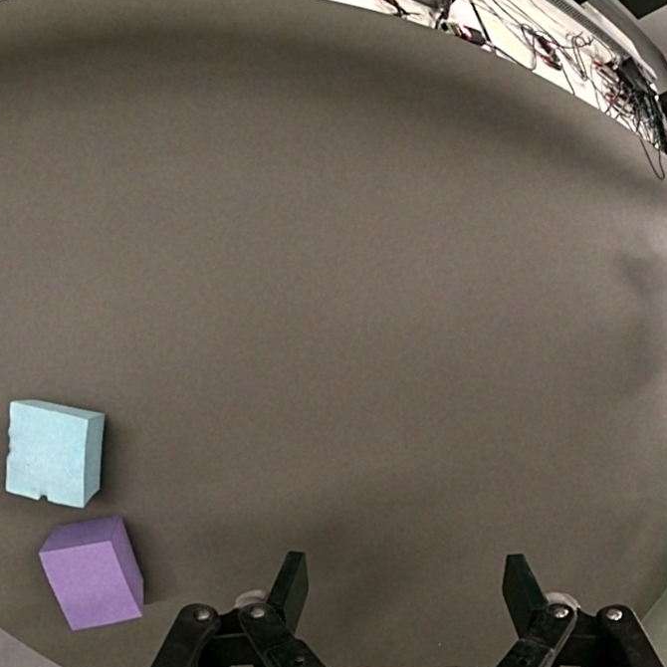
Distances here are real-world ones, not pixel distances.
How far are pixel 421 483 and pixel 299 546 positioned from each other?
0.14 metres

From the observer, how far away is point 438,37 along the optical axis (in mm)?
492

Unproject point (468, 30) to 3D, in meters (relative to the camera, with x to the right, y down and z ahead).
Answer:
(0.201, -0.522, 0.524)

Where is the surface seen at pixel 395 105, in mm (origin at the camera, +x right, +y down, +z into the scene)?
(66, -282, 437)

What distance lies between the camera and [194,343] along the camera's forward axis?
317 mm

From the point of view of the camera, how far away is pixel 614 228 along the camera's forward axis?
61.5cm

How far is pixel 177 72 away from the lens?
1.107ft

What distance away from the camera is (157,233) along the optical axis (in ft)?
1.04

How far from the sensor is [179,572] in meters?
0.28

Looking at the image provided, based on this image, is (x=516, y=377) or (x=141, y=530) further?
(x=516, y=377)

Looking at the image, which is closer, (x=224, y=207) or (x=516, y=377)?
(x=224, y=207)

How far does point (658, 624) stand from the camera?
1.674 feet

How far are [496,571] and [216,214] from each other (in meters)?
0.49

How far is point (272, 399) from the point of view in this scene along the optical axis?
0.34 metres

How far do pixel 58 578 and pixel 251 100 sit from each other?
1.450ft

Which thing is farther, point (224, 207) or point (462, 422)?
point (462, 422)

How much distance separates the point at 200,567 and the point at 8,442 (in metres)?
0.19
